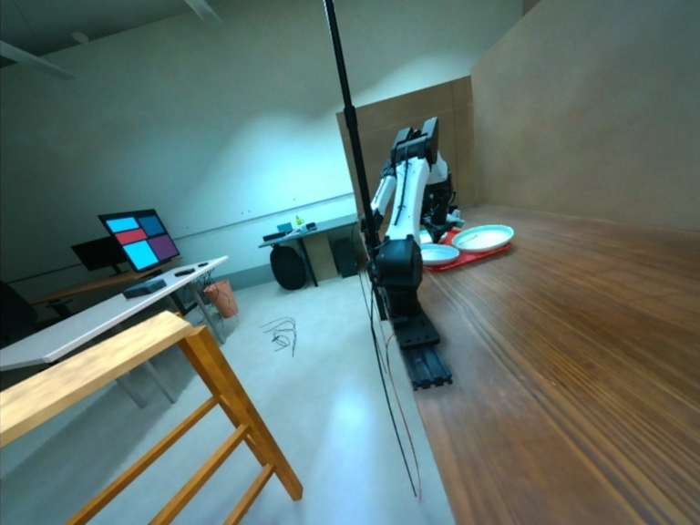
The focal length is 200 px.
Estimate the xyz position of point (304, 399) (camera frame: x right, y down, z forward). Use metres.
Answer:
(-0.258, 0.784, 1.165)

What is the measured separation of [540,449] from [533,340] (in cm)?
17.5

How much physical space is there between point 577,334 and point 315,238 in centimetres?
231.1

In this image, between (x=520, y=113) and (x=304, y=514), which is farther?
(x=520, y=113)

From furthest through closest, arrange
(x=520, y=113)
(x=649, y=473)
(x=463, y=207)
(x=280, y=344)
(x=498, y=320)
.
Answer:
(x=280, y=344) > (x=463, y=207) > (x=520, y=113) > (x=498, y=320) > (x=649, y=473)

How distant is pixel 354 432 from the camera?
951mm

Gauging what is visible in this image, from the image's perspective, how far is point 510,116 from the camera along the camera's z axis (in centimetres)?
96.4

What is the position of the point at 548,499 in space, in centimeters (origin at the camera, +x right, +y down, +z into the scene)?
(18.6, 22.3, 19.1)

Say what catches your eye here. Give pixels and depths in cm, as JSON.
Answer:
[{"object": "white plate", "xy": [478, 238], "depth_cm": 75.8}, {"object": "red tray", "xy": [468, 257], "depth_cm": 66.9}]

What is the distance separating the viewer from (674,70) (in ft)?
1.622

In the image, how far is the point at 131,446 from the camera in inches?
45.67

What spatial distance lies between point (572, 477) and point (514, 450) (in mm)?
45

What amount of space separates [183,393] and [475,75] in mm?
2729

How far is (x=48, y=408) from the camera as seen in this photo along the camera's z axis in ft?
1.156

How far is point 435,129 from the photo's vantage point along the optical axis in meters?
0.460

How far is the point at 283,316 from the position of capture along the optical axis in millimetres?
2067

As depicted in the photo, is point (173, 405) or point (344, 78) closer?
point (344, 78)

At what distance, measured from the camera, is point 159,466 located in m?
1.023
